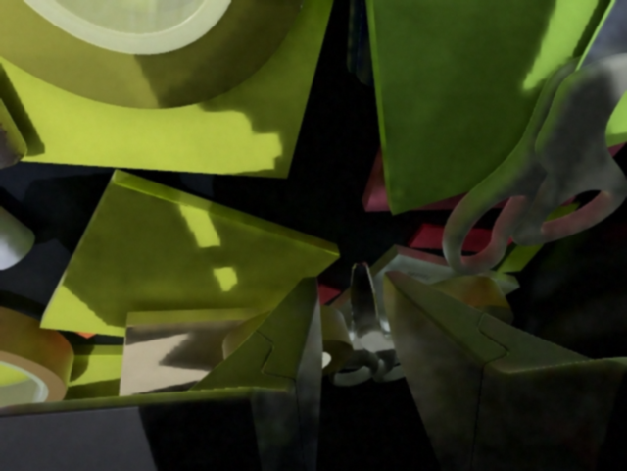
Query: Report the distance the point at column 326, row 229 lies ahead of the fingertips along the gripper's heading. Answer in a sentence.
Result: Measured along the approach axis, the fingertips are short of the point at column 326, row 229 by 3.1 centimeters.
Query: Which way is the point at column 326, row 229 from the fingertips, left or right, and how far? Answer in a sentence.
Result: In the left-right direction, the point at column 326, row 229 is displaced from the claw by 0.5 centimeters left.
Query: Please report the left/right offset of the point at column 290, row 238 from the gripper. Answer in a sentence.
Result: Seen from the wrist camera, the point at column 290, row 238 is offset from the fingertips by 1.7 centimeters left.
Query: pointing at the point at column 618, row 352: required horizontal and vertical move
Answer in a sentence.
Result: To aim the arm at the point at column 618, row 352, jog it 9.9 centimeters right and 3.5 centimeters down.
